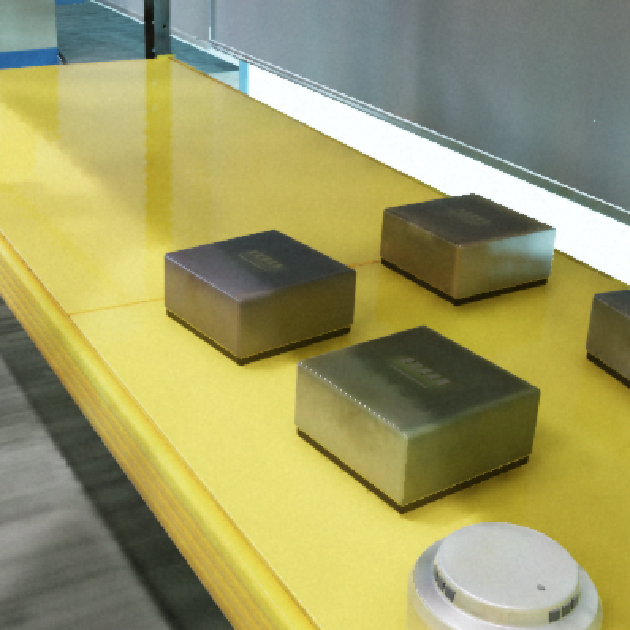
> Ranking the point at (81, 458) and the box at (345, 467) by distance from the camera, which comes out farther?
From the camera's viewpoint, the farther of the point at (81, 458) and the box at (345, 467) is the point at (81, 458).
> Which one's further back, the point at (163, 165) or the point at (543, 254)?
Of the point at (163, 165) and the point at (543, 254), the one with the larger depth is the point at (163, 165).
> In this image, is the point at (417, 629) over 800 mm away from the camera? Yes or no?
no
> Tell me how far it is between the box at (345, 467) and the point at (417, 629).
From the box at (345, 467) to the point at (417, 629) it is 160 mm.
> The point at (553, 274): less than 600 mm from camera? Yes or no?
no
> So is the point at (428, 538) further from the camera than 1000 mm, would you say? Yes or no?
no
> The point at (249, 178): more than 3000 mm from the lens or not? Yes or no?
no
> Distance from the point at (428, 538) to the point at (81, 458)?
The actual distance between the point at (81, 458) and the point at (428, 538) is close to 566 mm.
